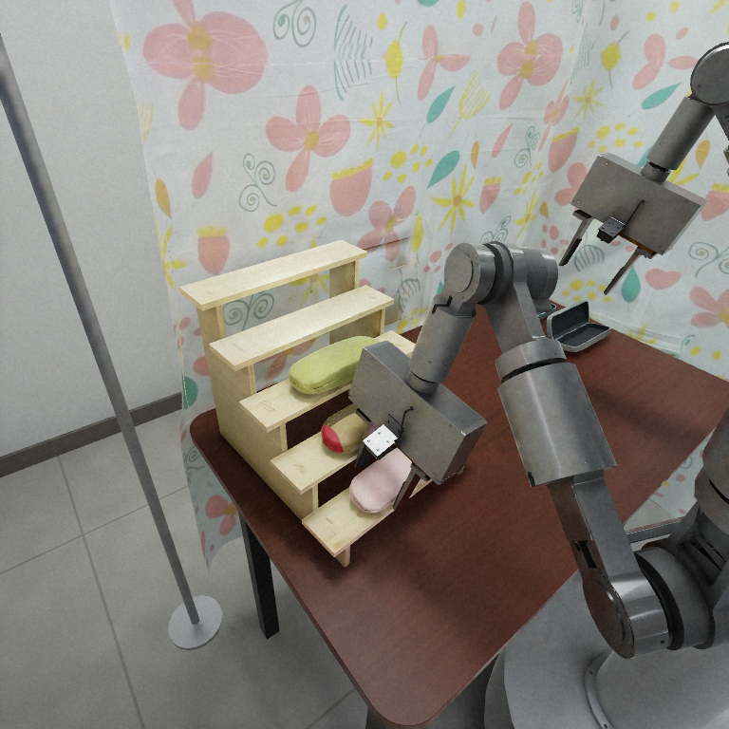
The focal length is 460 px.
Roughly how far is the green glasses case at <326, 370> from the gray glasses case at <584, 333> in the actual scene? Roughly is fine. 79 centimeters
Looking at this photo, what's the depth of the green glasses case at <326, 370>? Roughly is fine. 64 centimeters
The gray glasses case at <584, 333> or the wooden tiered stand at <243, 422>: which one is nearer the camera? the wooden tiered stand
